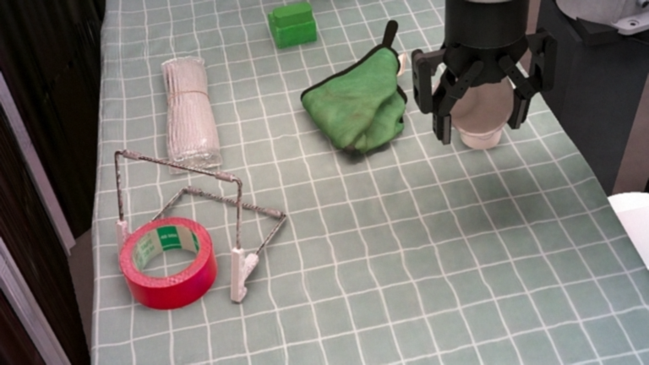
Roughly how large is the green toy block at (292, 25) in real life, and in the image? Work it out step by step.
Real span ≈ 6.4 cm
Edge pixels: (288, 5), (297, 45)
Span in pixels = √((297 − 288)² + (45 − 5)²) = 41 px
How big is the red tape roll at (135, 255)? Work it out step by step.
Real span ≈ 10.0 cm
Edge pixels: (125, 278), (212, 249)
Span in pixels = √((212 − 125)² + (278 − 249)²) = 92 px
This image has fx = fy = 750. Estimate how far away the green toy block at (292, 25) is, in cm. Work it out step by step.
Depth = focal length × real span / span in pixels = 750 × 6.4 / 41 = 117.1 cm
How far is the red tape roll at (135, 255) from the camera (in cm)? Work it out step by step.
Depth = focal length × real span / span in pixels = 750 × 10.0 / 92 = 81.5 cm
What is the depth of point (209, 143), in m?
1.009
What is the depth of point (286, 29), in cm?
117.0
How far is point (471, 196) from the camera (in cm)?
94.4
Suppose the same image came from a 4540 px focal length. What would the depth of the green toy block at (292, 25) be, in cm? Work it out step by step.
Depth = focal length × real span / span in pixels = 4540 × 6.4 / 41 = 708.7 cm
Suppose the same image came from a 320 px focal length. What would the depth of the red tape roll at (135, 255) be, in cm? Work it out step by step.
Depth = focal length × real span / span in pixels = 320 × 10.0 / 92 = 34.8 cm
